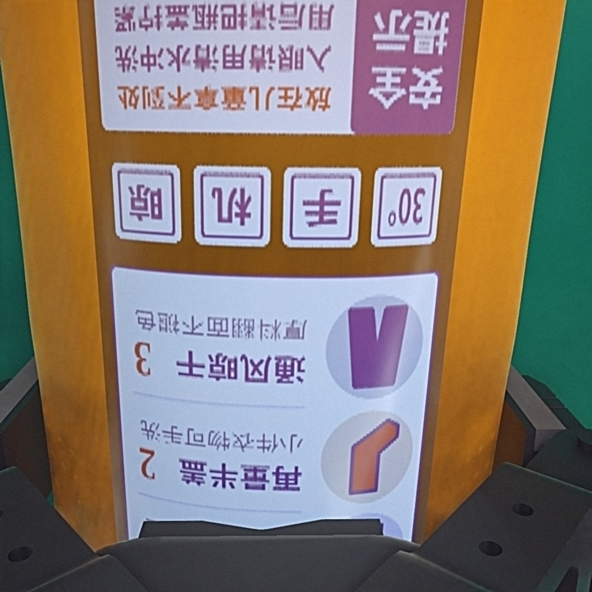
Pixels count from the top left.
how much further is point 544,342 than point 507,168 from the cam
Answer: about 72 millimetres
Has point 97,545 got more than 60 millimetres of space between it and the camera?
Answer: yes
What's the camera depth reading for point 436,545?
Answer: about 71 millimetres
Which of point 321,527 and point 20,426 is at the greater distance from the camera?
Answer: point 20,426
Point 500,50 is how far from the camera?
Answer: about 83 millimetres
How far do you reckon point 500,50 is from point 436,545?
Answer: about 59 millimetres
